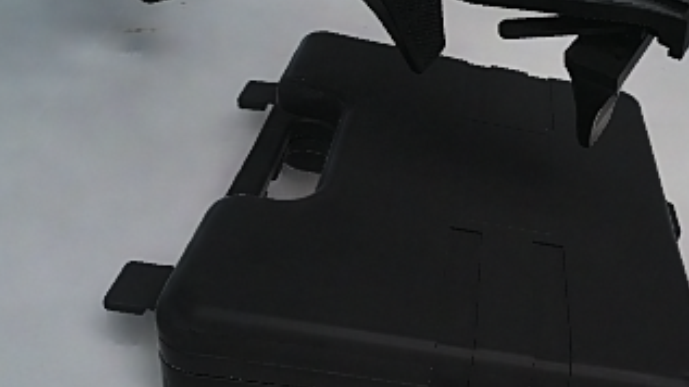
In terms of distance from the camera, by what margin does pixel (292, 151) exceed pixel (174, 322)? Approx. 160 mm
Is it pixel (579, 235) or the black carrying case seen at (442, 327) that's farther from the camera? Pixel (579, 235)
Could you estimate how far pixel (492, 183) is from the camera? Approx. 389 mm
the depth at pixel (296, 377)? Approx. 305 mm
Give an estimate of the distance between the black carrying case seen at (442, 327) and pixel (174, 322). Approx. 94 mm
From this vantage point, how far off is pixel (174, 335)? Approx. 305 mm
